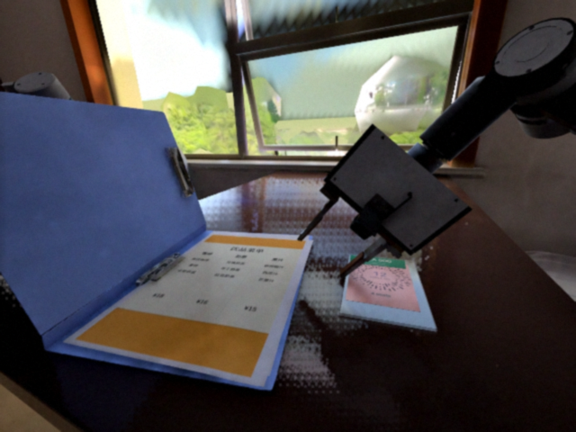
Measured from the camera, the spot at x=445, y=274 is 35.7 centimetres away.
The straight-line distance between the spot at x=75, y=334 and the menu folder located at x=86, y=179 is 18.2 centimetres.
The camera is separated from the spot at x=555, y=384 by 20.2 centimetres.
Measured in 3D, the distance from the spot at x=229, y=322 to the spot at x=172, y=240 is 22.4 centimetres.
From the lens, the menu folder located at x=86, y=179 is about 31.0 centimetres away.
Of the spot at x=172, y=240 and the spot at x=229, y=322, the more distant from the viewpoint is the spot at x=172, y=240.
